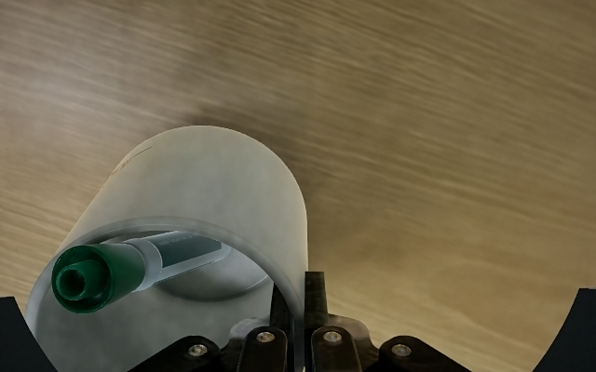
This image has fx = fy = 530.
Prompt: How far away does the point at (89,113) sit from the point where this was shot?
(1) 9.5 cm
(2) 28.2 cm
(3) 48.4 cm
(4) 16.4 cm
Response: (2) 28.2 cm

Prompt: How far back from the lens is the point at (582,46)?
(1) 38.7 cm
(2) 27.5 cm
(3) 19.5 cm
Response: (2) 27.5 cm

Prompt: Answer this for the image: the point at (332,211) closer to the camera than the point at (193,265)?
(1) No
(2) Yes
Response: (1) No

Prompt: Compute the depth of the point at (548,111) in camera coordinates.
(1) 28.4 cm
(2) 49.4 cm
Response: (1) 28.4 cm

Prompt: Can you tell how far the point at (162,359) is from the camera?
(1) 13.9 cm
(2) 23.9 cm
Response: (1) 13.9 cm

Prompt: What's the distance from my viewpoint to the point at (595,143)?
(1) 29.0 cm
(2) 51.4 cm
Response: (1) 29.0 cm

